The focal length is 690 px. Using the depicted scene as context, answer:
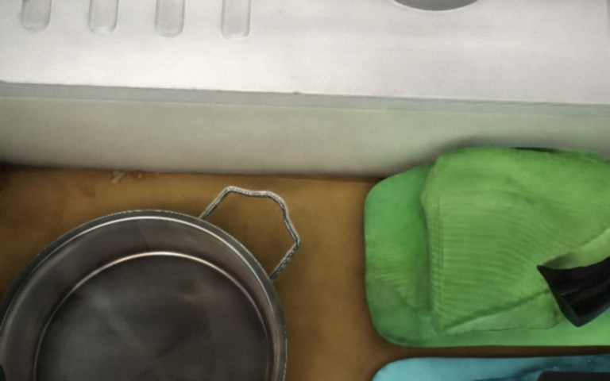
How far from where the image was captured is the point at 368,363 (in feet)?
0.844

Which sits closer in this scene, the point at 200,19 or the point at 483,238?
the point at 200,19

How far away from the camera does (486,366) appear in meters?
0.254

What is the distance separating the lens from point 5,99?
207 mm

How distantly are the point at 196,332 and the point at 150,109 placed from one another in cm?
9.1

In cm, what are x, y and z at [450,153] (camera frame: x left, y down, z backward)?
(-5.2, -1.3, -24.5)

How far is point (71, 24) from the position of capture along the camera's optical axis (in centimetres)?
19.0

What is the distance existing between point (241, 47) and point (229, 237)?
0.077 metres

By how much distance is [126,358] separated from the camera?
255mm

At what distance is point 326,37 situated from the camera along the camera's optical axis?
19.3 cm

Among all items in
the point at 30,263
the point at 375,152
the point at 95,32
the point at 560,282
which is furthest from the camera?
the point at 375,152

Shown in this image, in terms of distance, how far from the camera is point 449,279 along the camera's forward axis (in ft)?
0.747

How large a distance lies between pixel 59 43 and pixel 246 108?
56 mm

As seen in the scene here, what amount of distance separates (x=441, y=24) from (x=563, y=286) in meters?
0.090

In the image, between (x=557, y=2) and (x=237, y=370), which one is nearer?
(x=557, y=2)

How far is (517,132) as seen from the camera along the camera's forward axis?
231mm

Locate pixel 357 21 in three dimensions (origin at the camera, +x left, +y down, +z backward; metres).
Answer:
(-0.015, -0.048, -0.194)

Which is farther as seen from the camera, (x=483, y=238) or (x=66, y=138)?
(x=66, y=138)

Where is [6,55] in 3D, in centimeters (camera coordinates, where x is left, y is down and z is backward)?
(8.1, -3.6, -18.8)

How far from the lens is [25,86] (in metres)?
0.189

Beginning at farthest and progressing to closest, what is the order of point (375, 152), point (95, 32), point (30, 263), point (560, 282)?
point (375, 152) > point (30, 263) > point (560, 282) > point (95, 32)

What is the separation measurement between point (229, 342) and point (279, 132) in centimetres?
8.2

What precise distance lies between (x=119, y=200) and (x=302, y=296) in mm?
85
